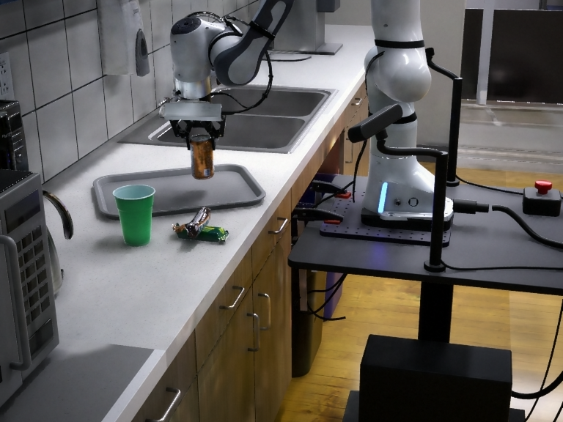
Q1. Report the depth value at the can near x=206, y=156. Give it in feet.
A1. Roughly 6.9 feet.

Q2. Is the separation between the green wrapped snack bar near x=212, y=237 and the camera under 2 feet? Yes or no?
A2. no

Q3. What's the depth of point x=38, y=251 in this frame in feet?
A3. The depth is 4.3 feet.

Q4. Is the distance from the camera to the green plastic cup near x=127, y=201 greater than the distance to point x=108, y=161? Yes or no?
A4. no

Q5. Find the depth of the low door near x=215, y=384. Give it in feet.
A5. Roughly 6.1 feet from the viewpoint.

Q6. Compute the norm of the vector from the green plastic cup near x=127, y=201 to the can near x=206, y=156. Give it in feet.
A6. Around 1.2 feet.

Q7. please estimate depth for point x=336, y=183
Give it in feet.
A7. It's about 7.7 feet away.

